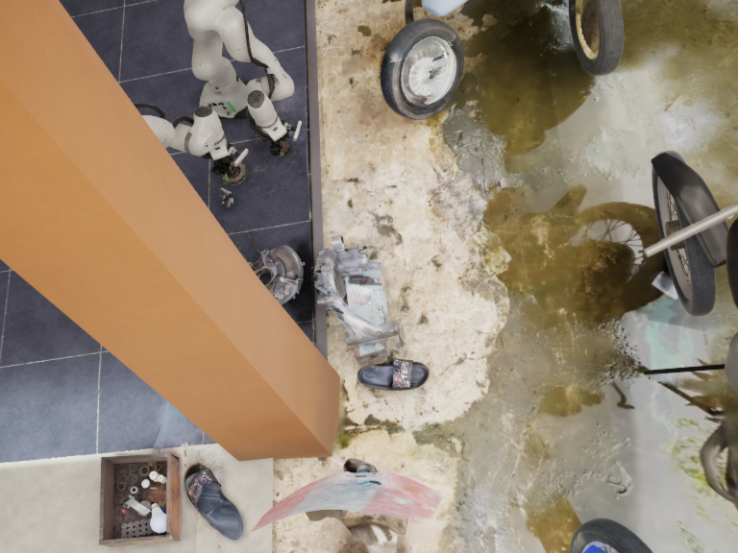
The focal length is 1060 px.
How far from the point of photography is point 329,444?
3.72 m

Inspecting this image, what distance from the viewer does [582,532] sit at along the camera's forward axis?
10.502ft

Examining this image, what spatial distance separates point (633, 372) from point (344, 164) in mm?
1452

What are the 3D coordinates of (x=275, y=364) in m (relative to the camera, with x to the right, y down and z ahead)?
(-0.282, 0.264, 3.194)

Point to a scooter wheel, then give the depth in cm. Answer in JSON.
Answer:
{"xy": [425, 76], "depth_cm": 419.7}

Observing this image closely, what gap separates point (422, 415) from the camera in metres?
3.82

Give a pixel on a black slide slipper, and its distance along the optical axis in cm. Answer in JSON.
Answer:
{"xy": [414, 377], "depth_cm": 386.9}

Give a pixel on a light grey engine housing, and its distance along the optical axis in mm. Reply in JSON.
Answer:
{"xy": [334, 260], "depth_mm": 3966}

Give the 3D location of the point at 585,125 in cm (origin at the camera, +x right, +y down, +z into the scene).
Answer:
(85.5, -59.7, 418.8)

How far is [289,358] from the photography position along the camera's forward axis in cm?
339.2

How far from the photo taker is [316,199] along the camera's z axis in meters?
4.21

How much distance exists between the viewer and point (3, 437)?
3970 millimetres

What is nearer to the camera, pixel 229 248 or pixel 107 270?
pixel 107 270

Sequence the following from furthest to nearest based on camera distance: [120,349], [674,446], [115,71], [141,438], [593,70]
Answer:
[115,71], [593,70], [141,438], [674,446], [120,349]

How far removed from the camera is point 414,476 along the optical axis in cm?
369.8

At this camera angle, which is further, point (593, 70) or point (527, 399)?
point (593, 70)

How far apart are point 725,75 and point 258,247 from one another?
76.21 inches

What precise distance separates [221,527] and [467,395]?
979 mm

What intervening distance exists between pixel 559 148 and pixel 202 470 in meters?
1.84

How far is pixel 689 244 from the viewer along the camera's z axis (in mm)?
3325

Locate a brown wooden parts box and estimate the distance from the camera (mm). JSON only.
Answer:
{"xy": [114, 534], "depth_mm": 3716}
